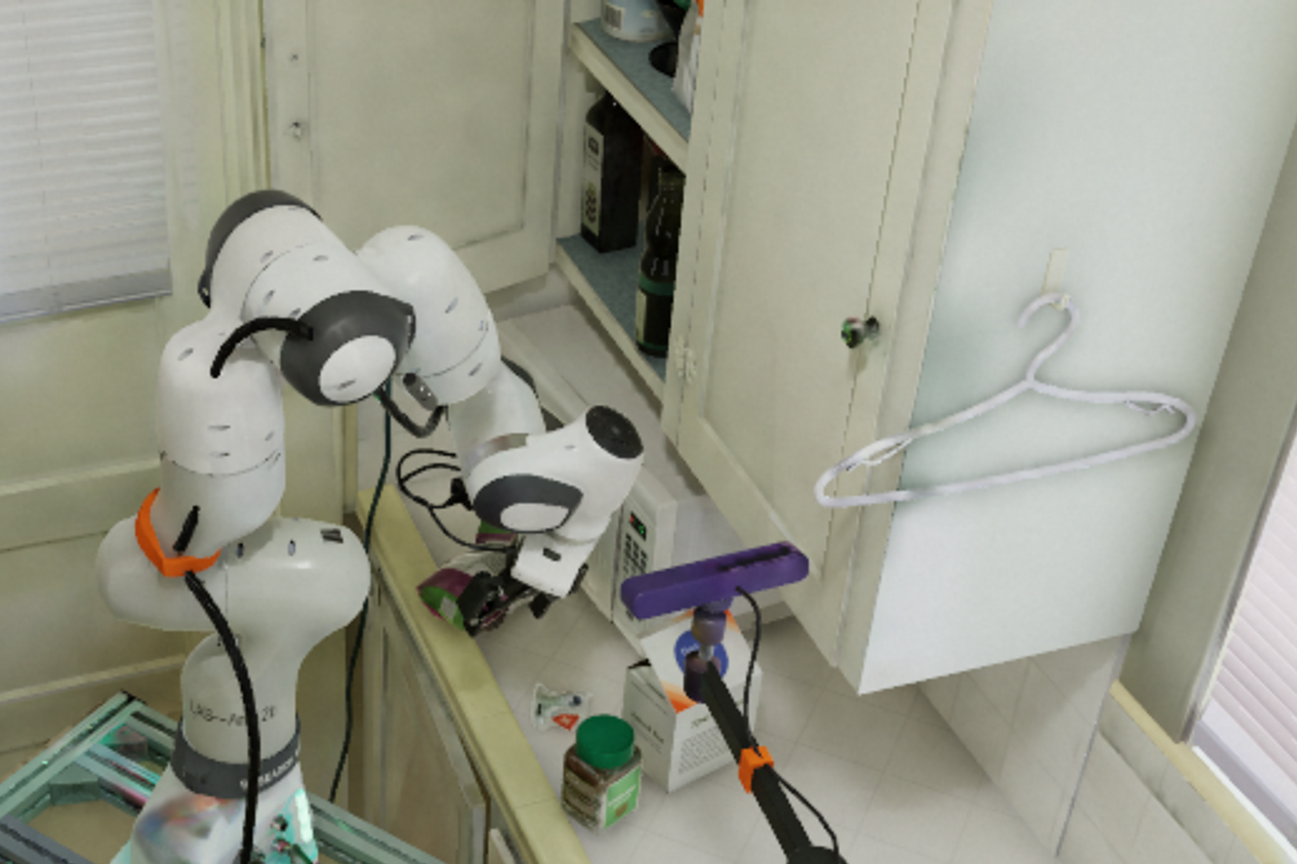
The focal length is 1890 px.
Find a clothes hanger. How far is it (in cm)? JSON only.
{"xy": [1070, 464], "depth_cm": 175.3}
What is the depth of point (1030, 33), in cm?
146.9
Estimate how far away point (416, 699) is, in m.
2.542
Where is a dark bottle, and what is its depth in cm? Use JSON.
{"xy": [612, 146], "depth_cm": 241.1}
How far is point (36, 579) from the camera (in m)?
2.726
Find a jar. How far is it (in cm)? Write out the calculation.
Location: (614, 802)
Endpoints: (561, 788), (640, 788)
Apparent size = 640 - 561 = 79 px
Actual size: about 9.0 cm
Depth = focal length * actual size / apparent size = 1890 * 9.0 / 79 = 215.3 cm
